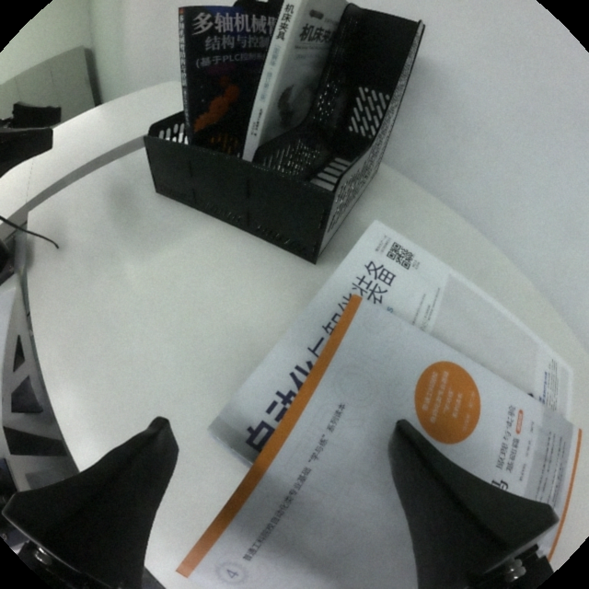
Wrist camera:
Operator: Tell me the distance between the camera and the black book stand at (x=179, y=168). Report lengths in mm.
Robot: 255
Operator: depth check: the surface at (x=255, y=401) beyond the surface at (x=513, y=180)? Yes or no?
Robot: No.
Operator: Need depth of the surface at (x=193, y=310) from the camera. Report lengths in mm.
Robot: 226
Operator: Figure out whether the surface at (x=124, y=375) or the surface at (x=202, y=150) is nearer the camera.
Robot: surface at (x=124, y=375)
Operator: Not the pixel distance, the real one: how far is the surface at (x=202, y=150) from the black book stand at (x=179, y=168)? Report lengths in mm.
Robot: 53
Operator: how far away is the surface at (x=255, y=401) from the surface at (x=513, y=180)
Report lengths in mm.
Robot: 436
Operator: From where this photo was taken, how far away is the surface at (x=519, y=156)? Report lengths in mm.
Robot: 240
Operator: Please tell me the depth of the surface at (x=293, y=237) as seen from the camera. Report lengths in mm.
Robot: 255
